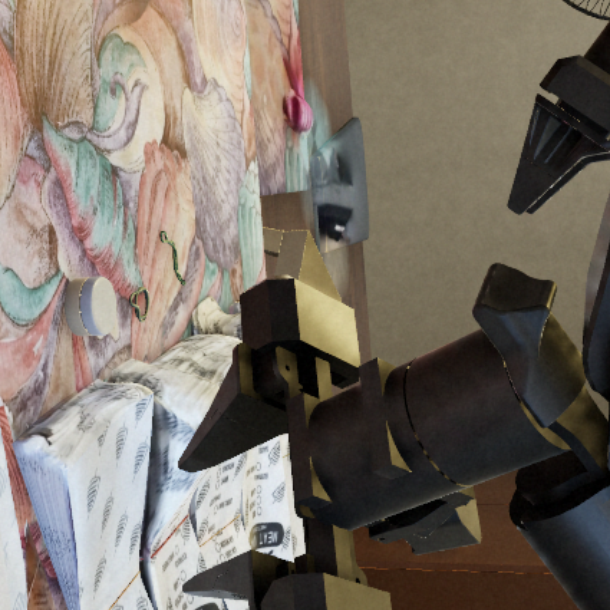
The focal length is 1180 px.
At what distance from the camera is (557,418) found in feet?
1.48

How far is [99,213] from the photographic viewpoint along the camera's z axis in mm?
820

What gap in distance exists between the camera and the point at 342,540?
510mm

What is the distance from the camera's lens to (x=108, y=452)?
738 millimetres

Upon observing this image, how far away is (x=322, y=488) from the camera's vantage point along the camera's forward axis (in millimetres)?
497

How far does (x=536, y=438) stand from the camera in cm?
45.1

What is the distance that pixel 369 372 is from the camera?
0.49m

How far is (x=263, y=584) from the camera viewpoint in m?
0.50

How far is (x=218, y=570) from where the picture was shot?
525 millimetres
